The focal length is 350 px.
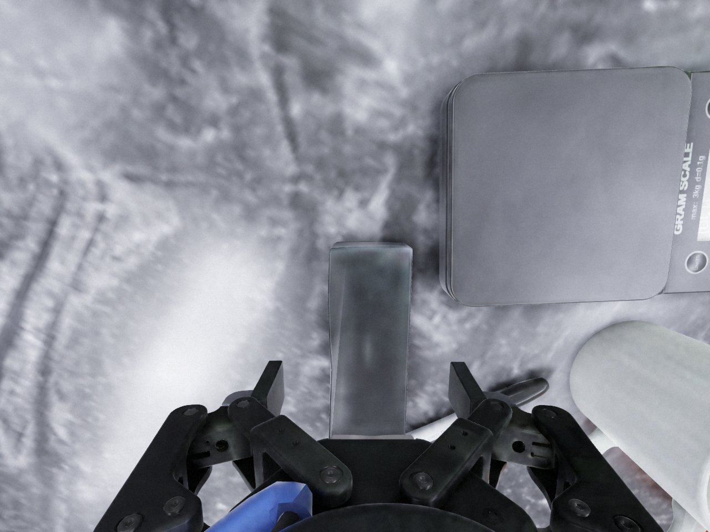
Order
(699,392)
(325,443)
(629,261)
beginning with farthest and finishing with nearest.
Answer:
(629,261)
(699,392)
(325,443)

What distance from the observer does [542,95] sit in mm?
185

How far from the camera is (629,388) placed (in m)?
0.19

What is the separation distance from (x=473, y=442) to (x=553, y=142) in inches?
6.34

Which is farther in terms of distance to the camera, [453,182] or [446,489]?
[453,182]

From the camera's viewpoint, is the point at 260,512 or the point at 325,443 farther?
the point at 325,443

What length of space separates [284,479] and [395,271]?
0.397 feet

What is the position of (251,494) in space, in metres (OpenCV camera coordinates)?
(-0.030, 0.065, 0.101)

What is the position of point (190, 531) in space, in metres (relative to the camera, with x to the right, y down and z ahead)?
(-0.043, 0.069, 0.091)

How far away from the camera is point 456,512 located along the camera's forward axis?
94mm

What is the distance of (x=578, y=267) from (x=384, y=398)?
13.7 cm

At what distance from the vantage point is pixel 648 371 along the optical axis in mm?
191

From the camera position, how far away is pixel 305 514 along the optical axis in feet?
0.26

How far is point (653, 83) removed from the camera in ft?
0.61

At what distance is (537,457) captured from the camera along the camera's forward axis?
0.437 feet

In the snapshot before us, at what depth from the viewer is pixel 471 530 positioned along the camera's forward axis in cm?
6.4

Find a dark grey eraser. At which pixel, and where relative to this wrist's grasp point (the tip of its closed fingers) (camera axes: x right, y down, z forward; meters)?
(358, 311), offset (-0.004, -0.031, 0.004)

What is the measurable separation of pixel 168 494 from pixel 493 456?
11.5 cm
